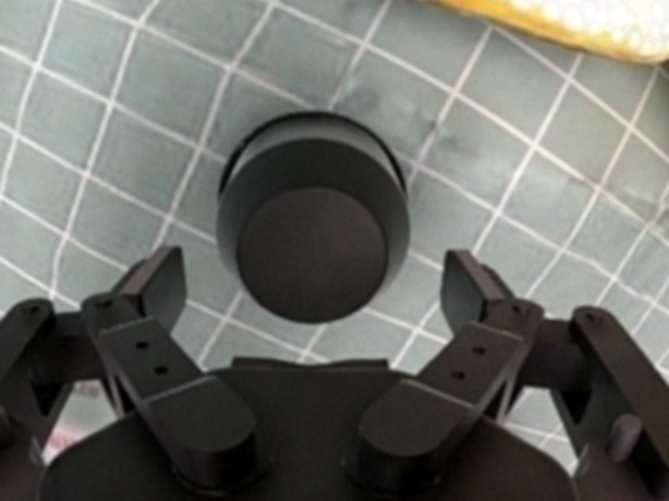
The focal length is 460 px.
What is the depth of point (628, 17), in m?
0.139
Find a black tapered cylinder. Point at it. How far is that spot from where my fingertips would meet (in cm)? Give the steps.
Where the fingertips would meet: at (313, 268), depth ≈ 15.3 cm
Black tapered cylinder: at (327, 218), depth ≈ 14.1 cm
Ahead = object depth − fingertip depth = 14.1 − 15.3 = -1.2 cm
Right of the fingertips ≈ 0.4 cm
Down from the fingertips ≈ -1.7 cm
Total distance = √(ahead² + right² + down²) = √((-1.2)² + 0.4² + (-1.7)²) = 2.1 cm
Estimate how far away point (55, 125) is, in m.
0.205
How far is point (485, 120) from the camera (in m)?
0.204
